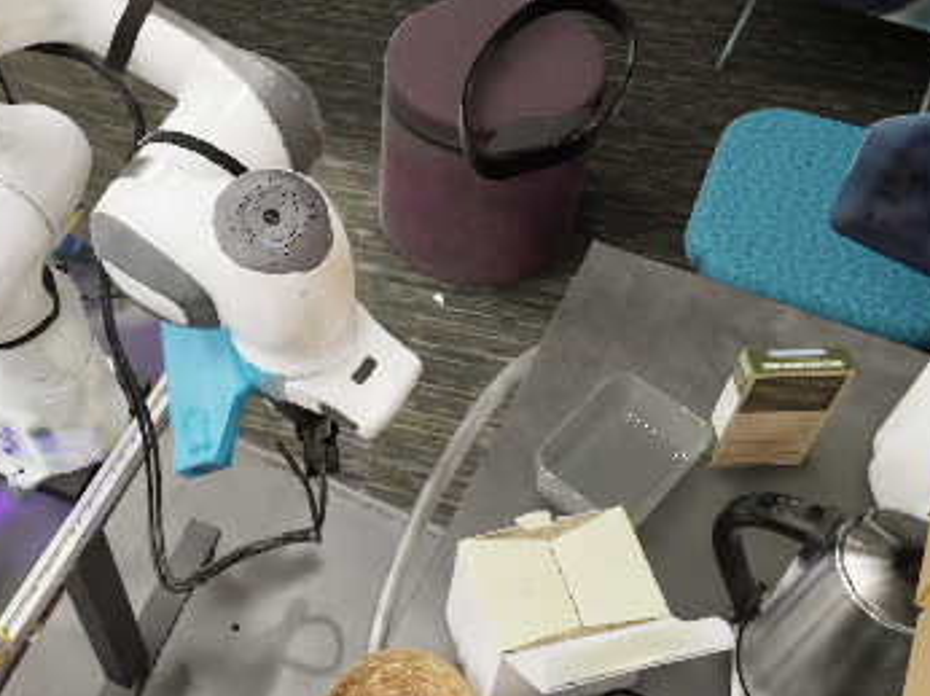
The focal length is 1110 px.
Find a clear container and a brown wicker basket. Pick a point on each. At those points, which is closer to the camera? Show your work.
Clear container: at (641, 450), depth ≈ 123.5 cm
Brown wicker basket: at (374, 694), depth ≈ 105.1 cm
Compare the depths: 105.1 < 123.5
Closer: brown wicker basket
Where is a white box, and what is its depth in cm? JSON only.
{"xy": [573, 635], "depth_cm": 110.4}
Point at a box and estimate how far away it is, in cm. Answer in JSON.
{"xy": [759, 417], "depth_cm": 115.3}
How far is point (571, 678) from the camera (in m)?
0.83
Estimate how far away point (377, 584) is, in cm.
208.3
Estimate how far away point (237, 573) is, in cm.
210.4
